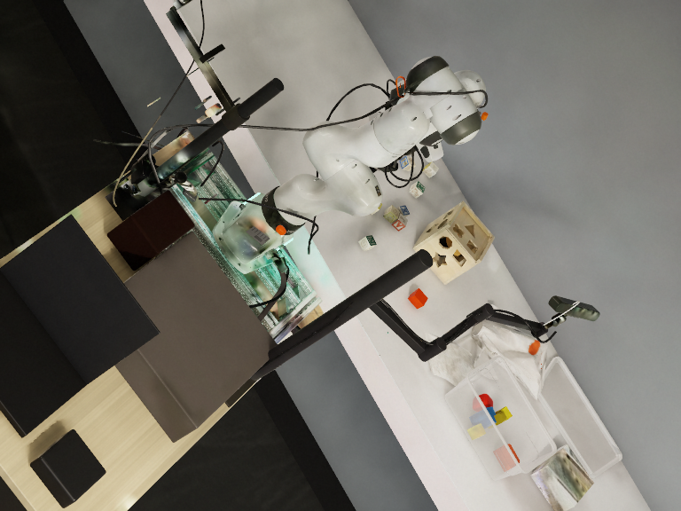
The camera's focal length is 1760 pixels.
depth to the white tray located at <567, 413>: 5.04 m.
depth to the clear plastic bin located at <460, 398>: 4.63 m.
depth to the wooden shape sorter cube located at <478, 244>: 4.90 m.
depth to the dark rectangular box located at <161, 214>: 4.19 m.
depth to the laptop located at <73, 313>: 3.84 m.
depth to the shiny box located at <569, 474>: 4.80 m.
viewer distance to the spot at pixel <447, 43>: 5.13 m.
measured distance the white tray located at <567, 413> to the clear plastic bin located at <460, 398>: 0.53 m.
